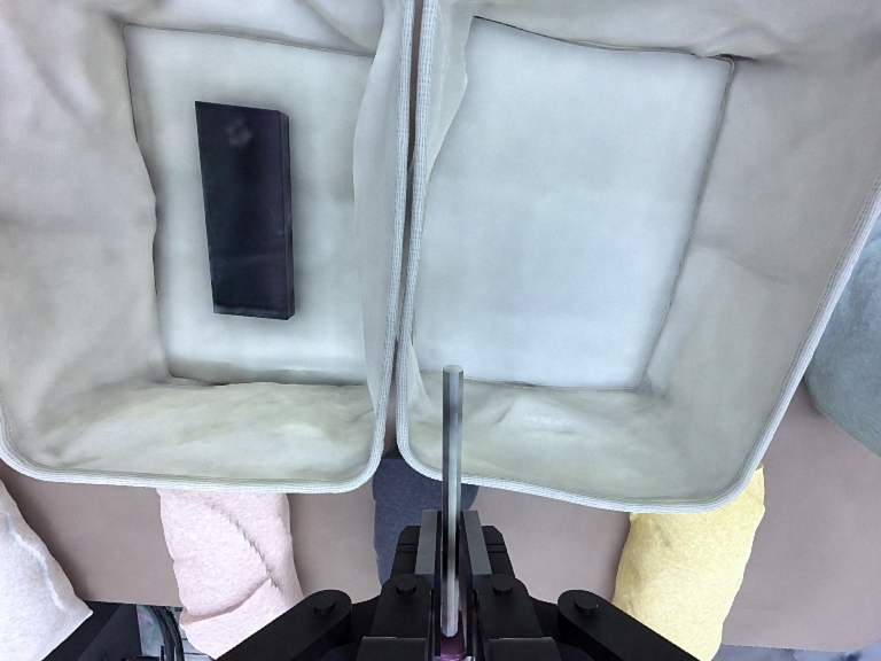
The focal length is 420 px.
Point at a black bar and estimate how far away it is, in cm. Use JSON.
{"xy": [248, 134], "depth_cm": 29.4}
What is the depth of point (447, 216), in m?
0.332
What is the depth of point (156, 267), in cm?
34.1
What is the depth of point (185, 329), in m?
0.358
